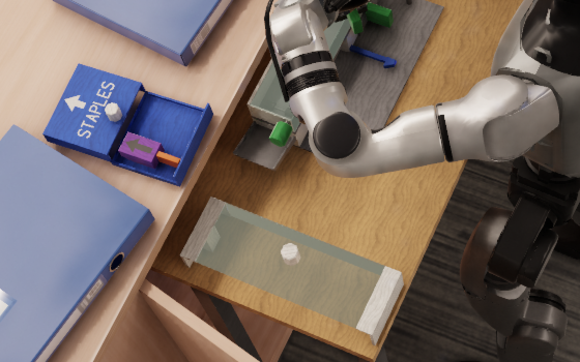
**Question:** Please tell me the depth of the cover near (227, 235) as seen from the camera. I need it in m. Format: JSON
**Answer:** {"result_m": 1.8}

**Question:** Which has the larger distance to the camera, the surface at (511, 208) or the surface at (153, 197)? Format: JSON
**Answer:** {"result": "surface at (511, 208)"}

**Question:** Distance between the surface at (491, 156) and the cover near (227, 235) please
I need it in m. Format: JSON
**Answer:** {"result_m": 0.4}

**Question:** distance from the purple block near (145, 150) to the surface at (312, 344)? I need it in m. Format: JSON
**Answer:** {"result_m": 0.9}

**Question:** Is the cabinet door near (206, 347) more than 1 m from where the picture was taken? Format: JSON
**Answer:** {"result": true}

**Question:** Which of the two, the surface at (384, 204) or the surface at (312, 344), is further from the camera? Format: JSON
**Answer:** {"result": "surface at (312, 344)"}

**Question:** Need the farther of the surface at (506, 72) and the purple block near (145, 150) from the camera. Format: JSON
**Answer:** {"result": "purple block near (145, 150)"}

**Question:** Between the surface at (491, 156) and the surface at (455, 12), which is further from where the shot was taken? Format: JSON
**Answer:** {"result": "surface at (455, 12)"}

